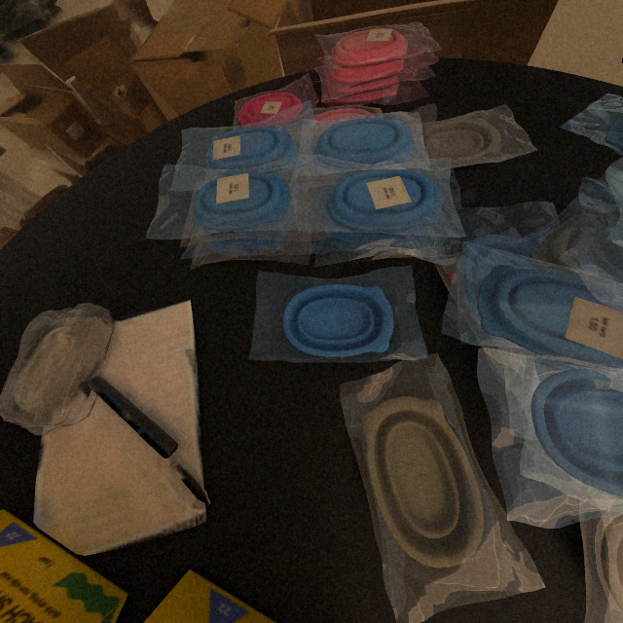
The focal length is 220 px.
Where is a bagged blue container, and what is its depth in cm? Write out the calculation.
Location: (379, 310)
Opposite edges: (254, 317), (416, 312)
Span in the image = sqrt((416 - 254)**2 + (317 - 312)**2) = 162 px
Real span ~ 20.9 cm
Distance = focal length * real span / span in the image = 220 * 20.9 / 162 = 28.4 cm
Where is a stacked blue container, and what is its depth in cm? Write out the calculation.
Location: (340, 140)
Opposite edges: (309, 145), (422, 134)
Span in the image = sqrt((422 - 309)**2 + (145 - 134)**2) = 114 px
Real span ~ 16.0 cm
Distance = focal length * real span / span in the image = 220 * 16.0 / 114 = 30.9 cm
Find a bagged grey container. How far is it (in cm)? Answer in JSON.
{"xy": [429, 482], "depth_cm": 21.5}
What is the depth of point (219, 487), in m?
0.245
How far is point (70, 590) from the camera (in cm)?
20.6
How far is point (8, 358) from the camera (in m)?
0.332
